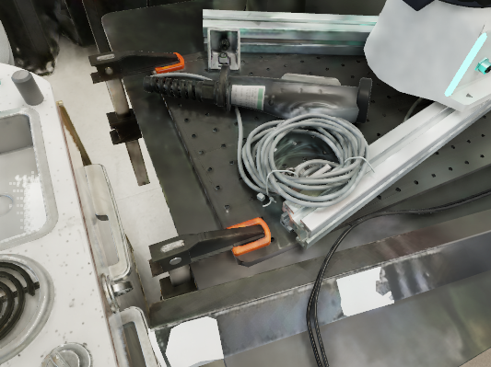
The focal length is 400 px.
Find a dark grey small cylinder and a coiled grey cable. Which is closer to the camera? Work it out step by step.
Dark grey small cylinder: at (29, 84), depth ≈ 60.7 cm
Coiled grey cable: at (263, 171), depth ≈ 38.9 cm
Depths: 38.9 < 60.7
Closer: coiled grey cable
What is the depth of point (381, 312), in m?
0.365
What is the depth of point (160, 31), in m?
0.561
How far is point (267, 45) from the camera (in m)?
0.529
